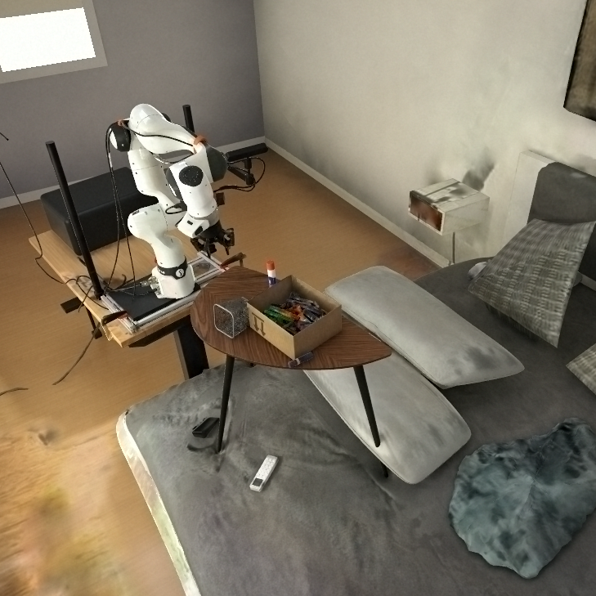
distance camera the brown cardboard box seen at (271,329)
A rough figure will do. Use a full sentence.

The camera depth at the brown cardboard box seen at (271,329) is 1.7 m.

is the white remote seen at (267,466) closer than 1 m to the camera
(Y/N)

N.

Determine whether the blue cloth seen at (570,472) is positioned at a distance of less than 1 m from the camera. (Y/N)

N.

